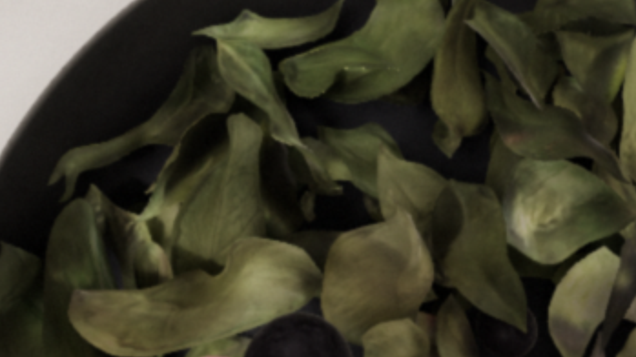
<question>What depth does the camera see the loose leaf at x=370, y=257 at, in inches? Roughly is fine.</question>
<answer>Its depth is about 4 inches.</answer>
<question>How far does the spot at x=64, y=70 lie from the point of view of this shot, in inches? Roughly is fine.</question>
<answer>It's roughly 4 inches from the lens.</answer>
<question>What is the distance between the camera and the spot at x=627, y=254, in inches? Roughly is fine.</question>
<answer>5 inches.</answer>
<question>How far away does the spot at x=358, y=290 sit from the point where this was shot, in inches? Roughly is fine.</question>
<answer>Roughly 4 inches.</answer>
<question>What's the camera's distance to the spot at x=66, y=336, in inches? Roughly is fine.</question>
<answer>That's 4 inches.</answer>
